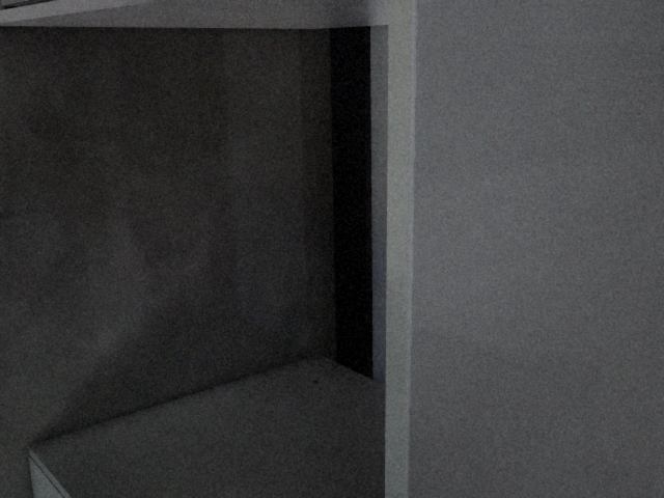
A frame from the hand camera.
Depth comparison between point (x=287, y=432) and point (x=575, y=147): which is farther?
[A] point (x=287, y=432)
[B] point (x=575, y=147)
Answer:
[A]
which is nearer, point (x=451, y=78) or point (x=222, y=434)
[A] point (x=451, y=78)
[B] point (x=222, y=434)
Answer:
[A]
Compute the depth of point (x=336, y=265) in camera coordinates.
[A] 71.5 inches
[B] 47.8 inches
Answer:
[B]
